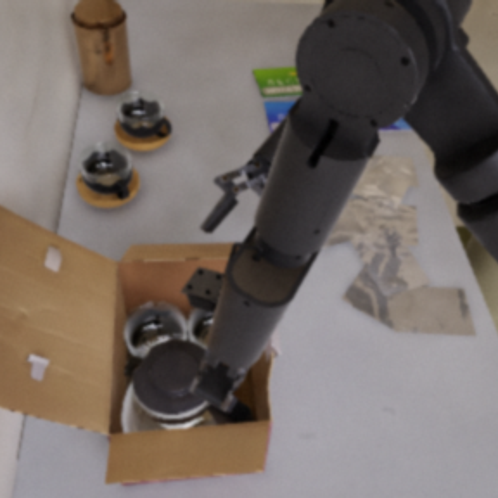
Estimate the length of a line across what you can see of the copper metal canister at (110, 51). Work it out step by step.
Physical size: about 8.7 cm
Endpoints: (78, 55), (129, 50)
Apparent size = sqrt((129 - 78)^2 + (55 - 50)^2) = 51 px
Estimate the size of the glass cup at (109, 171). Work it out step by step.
Physical size: about 7.2 cm
Endpoints: (81, 171), (133, 171)
Apparent size = 133 - 81 = 52 px
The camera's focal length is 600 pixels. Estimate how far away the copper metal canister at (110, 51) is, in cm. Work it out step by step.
Distance from the camera = focal length * physical size / apparent size = 600 * 8.7 / 51 = 102.4 cm
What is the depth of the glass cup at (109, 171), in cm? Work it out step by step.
Distance from the camera = focal length * physical size / apparent size = 600 * 7.2 / 52 = 83.1 cm
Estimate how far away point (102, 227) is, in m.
0.868
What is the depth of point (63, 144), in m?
0.921
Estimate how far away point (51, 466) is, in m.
0.643
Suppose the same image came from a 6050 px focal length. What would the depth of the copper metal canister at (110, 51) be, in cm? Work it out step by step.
Distance from the camera = focal length * physical size / apparent size = 6050 * 8.7 / 51 = 1032.1 cm
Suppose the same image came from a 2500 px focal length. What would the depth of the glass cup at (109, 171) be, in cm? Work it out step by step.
Distance from the camera = focal length * physical size / apparent size = 2500 * 7.2 / 52 = 346.2 cm
